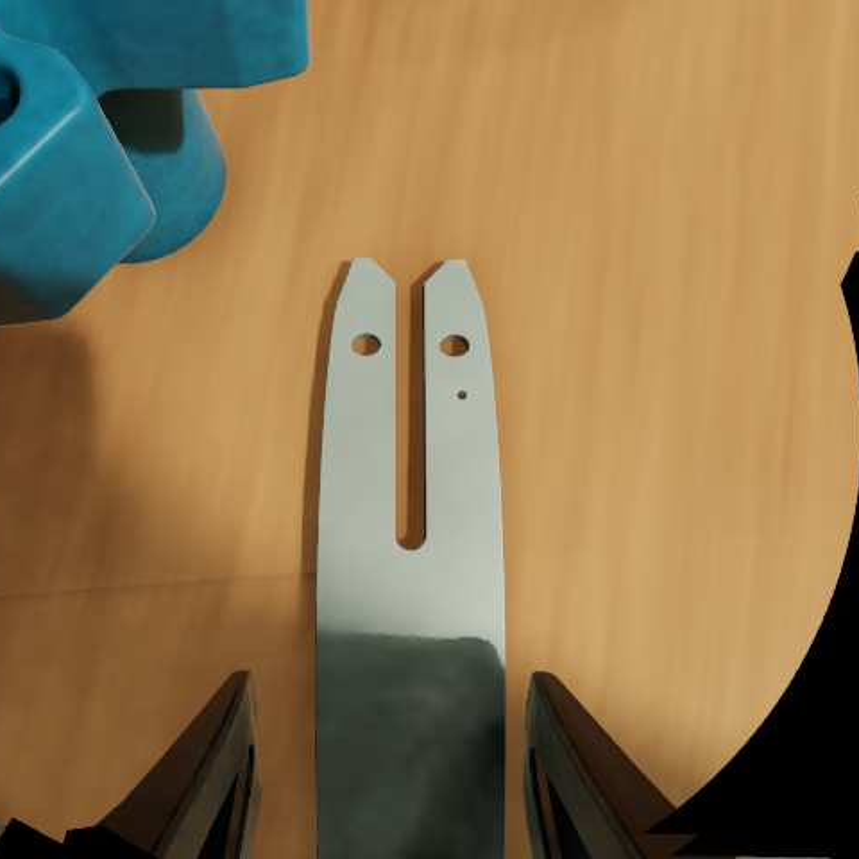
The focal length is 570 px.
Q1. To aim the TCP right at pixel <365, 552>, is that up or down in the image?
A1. Up.

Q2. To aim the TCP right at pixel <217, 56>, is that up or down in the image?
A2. Up.

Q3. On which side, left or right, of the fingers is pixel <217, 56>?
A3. Left.

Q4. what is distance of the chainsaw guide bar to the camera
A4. About 118 mm.

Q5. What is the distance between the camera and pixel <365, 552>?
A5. About 120 mm.

